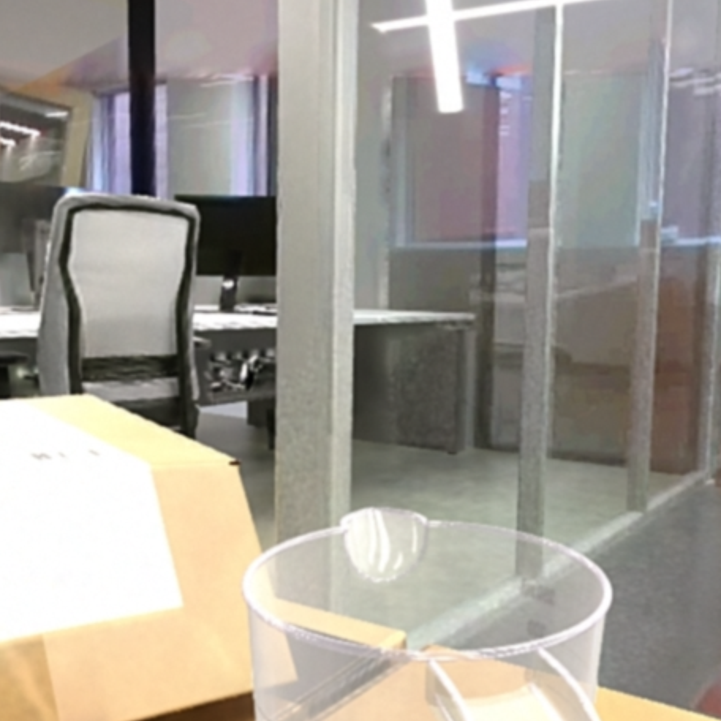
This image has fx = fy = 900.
1. Along the viewing direction, how far away is pixel 83,603?
About 280 millimetres
2. From the viewpoint of this shot, is pixel 157,598 under 570 millimetres away?
Yes
3. How much distance separates the camera from pixel 158,682?
About 279 millimetres
4. Which is nearer to us in this shot, pixel 237,593 or pixel 16,674?
Pixel 16,674
5. Estimate the distance between the camera and pixel 188,476.
About 320 millimetres
6. How far is pixel 68,484 from me, looking through this camera?
About 296 millimetres
